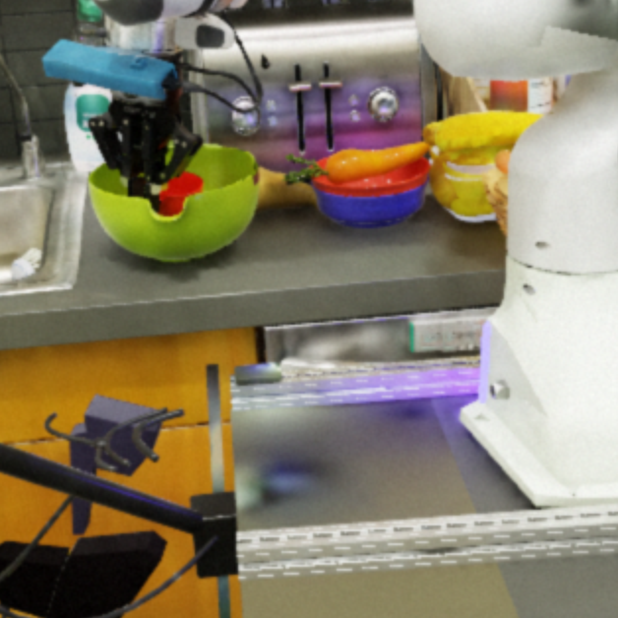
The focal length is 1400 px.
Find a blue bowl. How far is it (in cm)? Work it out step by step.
Location: (335, 209)
Endpoints: (317, 206), (424, 199)
Size in the image = √((424 - 317)² + (206 - 199)²) = 107 px
Real size ≈ 12.2 cm
Depth = focal length · real size / size in the image = 1400 · 12.2 / 107 = 159.6 cm
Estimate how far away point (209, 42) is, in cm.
143.0
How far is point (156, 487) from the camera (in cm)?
154.5
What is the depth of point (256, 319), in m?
1.45
